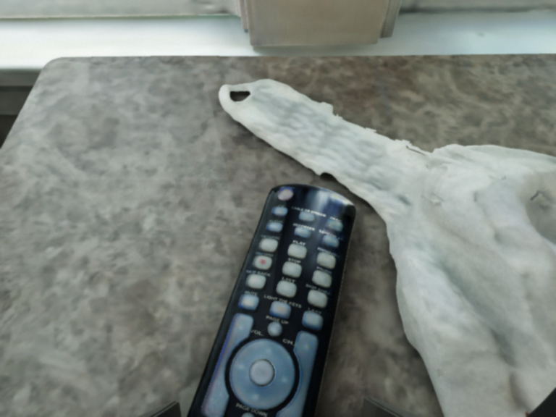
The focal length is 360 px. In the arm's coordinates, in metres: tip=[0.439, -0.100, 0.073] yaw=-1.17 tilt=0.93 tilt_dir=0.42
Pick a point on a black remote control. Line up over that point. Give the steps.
Black remote control: at (287, 291)
Where the gripper would land: (272, 409)
Offset right in the picture ≈ 0.008 m
Offset up in the picture ≈ 0.044 m
Picture right, in the arm's axes = (cos(yaw), sin(yaw)) = (cos(-1.17), sin(-1.17)) = (0.390, -0.921)
Picture up, in the arm's axes = (-sin(yaw), cos(yaw)) = (0.921, 0.390)
Move = offset right × picture right + offset up × picture up = 0.008 × (0.390, -0.921) + 0.044 × (0.921, 0.390) = (0.044, 0.010) m
Target = tip + move = (0.439, -0.100) + (0.044, 0.010) = (0.483, -0.090) m
Length of the move = √(0.044² + 0.010²) = 0.045 m
Lined up already (within 0.02 m)? 0.045 ≥ 0.02, so no
